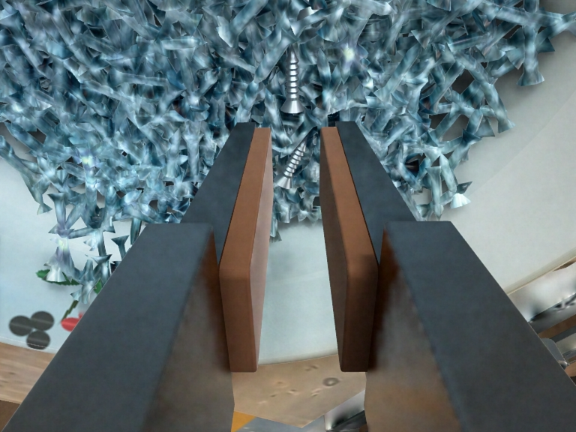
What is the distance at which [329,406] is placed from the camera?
0.700 ft

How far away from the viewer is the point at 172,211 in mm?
118

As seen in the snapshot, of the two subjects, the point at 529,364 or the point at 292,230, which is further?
the point at 292,230

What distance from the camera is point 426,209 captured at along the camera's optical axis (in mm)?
103

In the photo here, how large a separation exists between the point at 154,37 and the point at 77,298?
6.8 cm

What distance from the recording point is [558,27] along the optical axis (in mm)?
80

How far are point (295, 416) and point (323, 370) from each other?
0.160ft

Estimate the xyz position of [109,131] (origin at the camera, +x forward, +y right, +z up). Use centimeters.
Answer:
(9.7, -4.1, 2.0)

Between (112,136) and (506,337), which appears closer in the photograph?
(506,337)

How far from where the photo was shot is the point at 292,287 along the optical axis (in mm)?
119

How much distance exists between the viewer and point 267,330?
0.408 feet

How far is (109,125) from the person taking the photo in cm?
9.7

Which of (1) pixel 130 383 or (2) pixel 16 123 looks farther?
(2) pixel 16 123

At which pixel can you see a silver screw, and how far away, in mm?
[293,90], 90 mm

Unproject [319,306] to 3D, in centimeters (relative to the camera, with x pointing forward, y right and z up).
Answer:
(12.1, 0.9, -2.6)

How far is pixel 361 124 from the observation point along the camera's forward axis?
9.6 cm

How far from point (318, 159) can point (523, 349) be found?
7.9 centimetres

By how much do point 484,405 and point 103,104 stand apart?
97 millimetres
